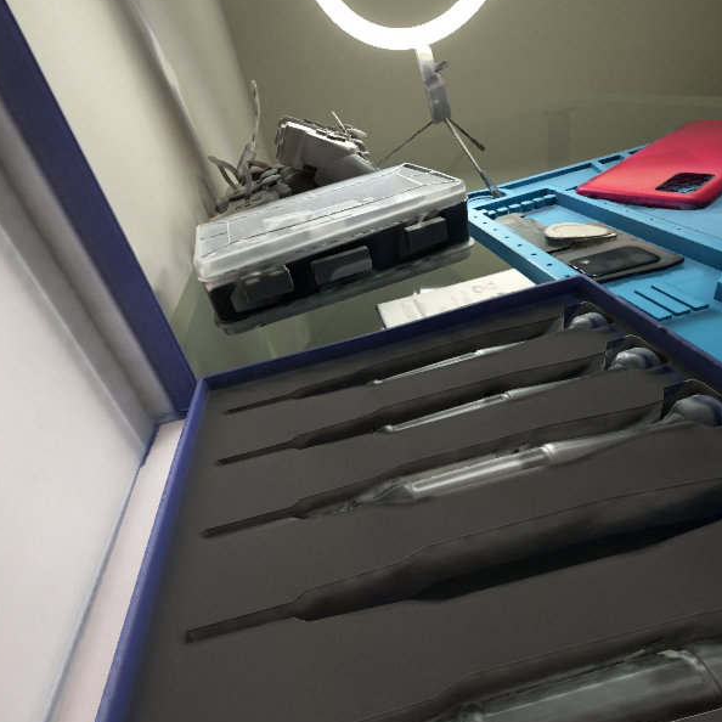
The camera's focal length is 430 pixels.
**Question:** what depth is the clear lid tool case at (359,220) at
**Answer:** 22.7 centimetres.

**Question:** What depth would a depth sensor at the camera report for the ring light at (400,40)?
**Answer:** 34.2 centimetres.

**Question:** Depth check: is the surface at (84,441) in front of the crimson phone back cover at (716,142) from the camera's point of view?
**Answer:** Yes.

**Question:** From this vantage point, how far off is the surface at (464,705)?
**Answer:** 8.1 centimetres.

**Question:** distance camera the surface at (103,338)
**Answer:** 16.1 centimetres.

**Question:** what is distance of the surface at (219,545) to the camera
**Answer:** 10.6 centimetres.

